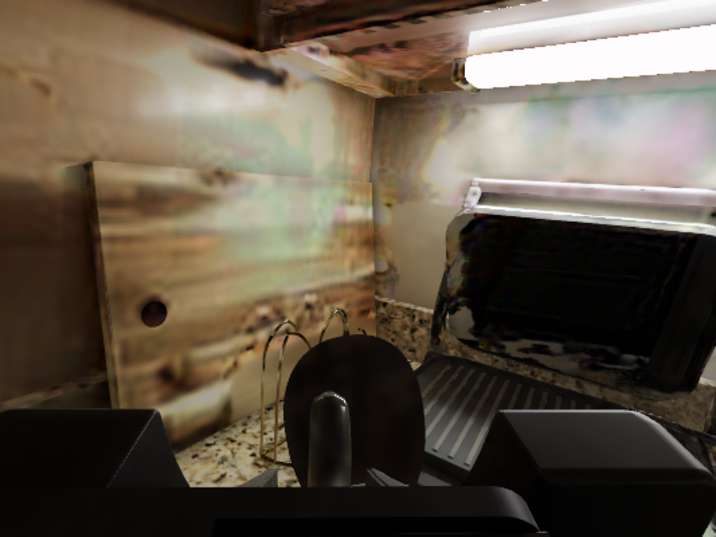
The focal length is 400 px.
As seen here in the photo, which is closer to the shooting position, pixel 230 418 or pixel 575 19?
pixel 575 19

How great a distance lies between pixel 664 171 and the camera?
21.06 inches

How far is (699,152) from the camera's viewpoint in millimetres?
515

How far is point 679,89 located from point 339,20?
1.395 ft

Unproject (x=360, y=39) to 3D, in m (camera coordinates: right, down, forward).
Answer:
(0.002, -0.294, 0.517)

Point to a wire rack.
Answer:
[280,368]

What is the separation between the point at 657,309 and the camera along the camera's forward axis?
1.438 feet

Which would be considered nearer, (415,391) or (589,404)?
(415,391)

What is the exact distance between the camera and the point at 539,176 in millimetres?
615

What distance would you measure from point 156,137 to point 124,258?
0.137 meters

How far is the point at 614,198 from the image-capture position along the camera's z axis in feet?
1.769

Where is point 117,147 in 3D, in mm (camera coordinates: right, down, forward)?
(-242, -122, 390)

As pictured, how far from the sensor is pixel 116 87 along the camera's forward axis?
38.0 centimetres

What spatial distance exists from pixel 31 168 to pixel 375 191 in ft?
1.786

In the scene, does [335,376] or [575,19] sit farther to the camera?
[575,19]

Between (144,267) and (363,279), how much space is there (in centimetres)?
41.0

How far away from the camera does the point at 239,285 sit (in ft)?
1.656

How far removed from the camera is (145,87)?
1.322 ft
